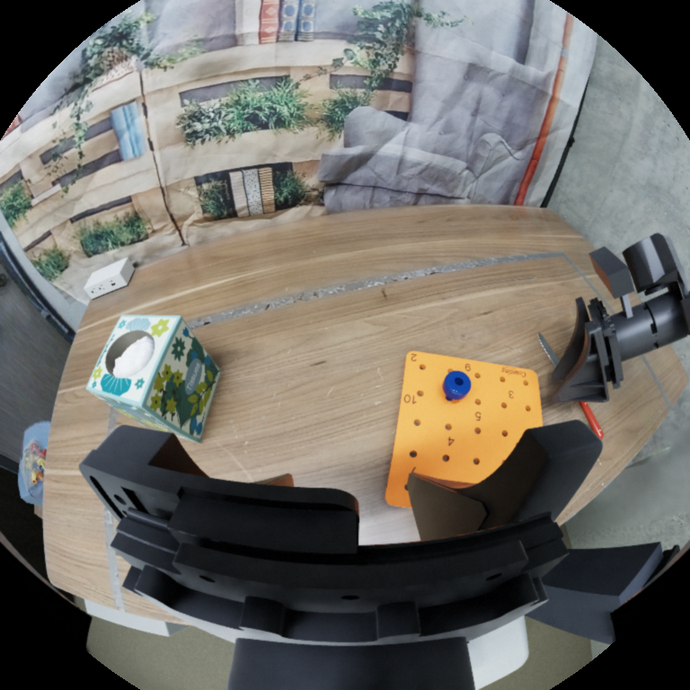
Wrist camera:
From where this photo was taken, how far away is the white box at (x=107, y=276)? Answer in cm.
47.7
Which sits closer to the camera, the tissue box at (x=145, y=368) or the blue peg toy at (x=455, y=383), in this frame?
tissue box
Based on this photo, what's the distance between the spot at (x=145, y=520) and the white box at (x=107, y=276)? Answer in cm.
72.2
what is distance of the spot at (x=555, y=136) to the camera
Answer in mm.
479
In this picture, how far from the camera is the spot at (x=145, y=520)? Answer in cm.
3.5
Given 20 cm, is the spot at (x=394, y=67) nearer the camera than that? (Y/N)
N
